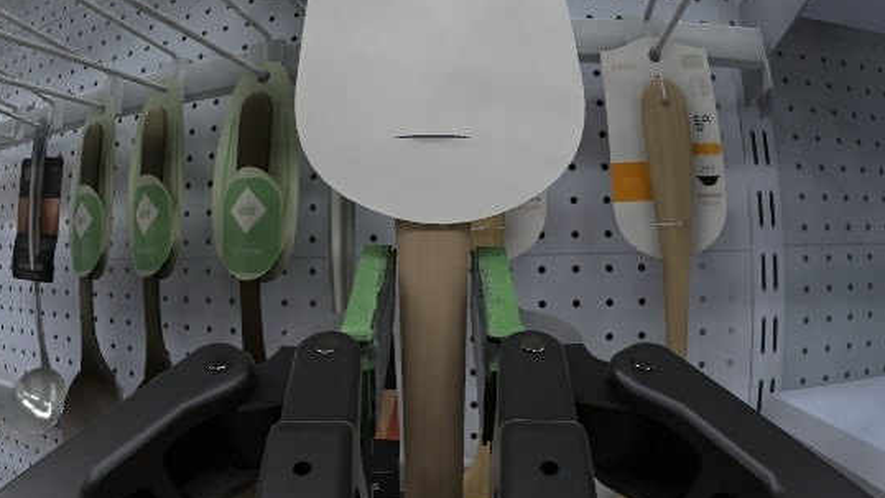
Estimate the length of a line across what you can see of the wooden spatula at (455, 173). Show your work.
Physical span ≈ 5.8 cm
Edge pixels: (343, 196), (577, 149)
Span in the image = √((577 − 343)² + (196 − 149)²) = 239 px
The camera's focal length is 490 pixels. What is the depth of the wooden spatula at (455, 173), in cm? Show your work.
Distance = focal length × physical span / span in the image = 490 × 5.8 / 239 = 11.9 cm
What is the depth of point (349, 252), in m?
0.299
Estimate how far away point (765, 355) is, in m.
0.316
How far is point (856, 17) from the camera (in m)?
0.294
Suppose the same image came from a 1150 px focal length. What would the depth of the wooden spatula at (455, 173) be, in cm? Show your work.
Distance = focal length × physical span / span in the image = 1150 × 5.8 / 239 = 27.9 cm
